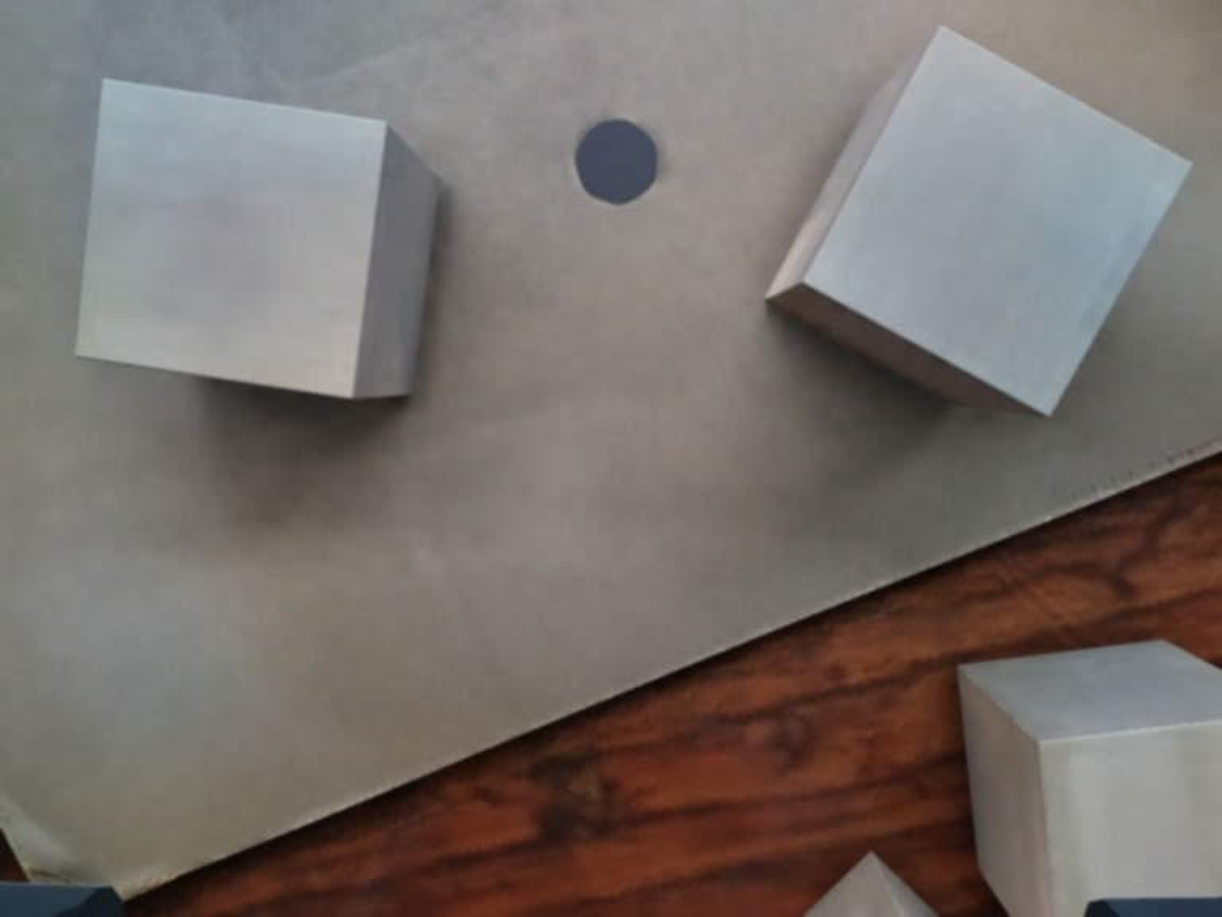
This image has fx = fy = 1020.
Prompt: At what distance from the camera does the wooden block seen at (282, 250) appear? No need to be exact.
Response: Depth: 0.21 m.

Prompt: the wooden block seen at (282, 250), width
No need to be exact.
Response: 0.08 m

